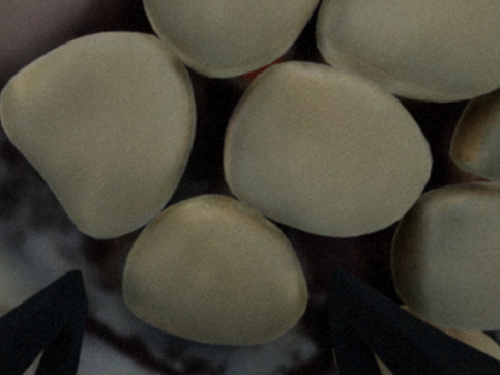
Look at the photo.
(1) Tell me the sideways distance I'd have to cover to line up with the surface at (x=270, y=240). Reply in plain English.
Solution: 1.8 centimeters right, approximately.
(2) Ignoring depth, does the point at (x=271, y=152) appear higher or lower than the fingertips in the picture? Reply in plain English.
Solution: The point at (x=271, y=152) is higher in the picture.
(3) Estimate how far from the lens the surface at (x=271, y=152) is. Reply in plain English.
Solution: Roughly 10.2 centimeters from the viewpoint.
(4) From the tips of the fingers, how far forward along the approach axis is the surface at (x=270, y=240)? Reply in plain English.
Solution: About 0.6 centimeters.
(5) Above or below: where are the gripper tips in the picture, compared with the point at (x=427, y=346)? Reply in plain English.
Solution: The gripper tips appear above the point at (x=427, y=346) in the picture.
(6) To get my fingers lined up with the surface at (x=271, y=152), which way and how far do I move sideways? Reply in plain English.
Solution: My estimate is 1.6 centimeters right.
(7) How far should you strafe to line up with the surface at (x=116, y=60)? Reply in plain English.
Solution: My estimate is 2.2 centimeters left.
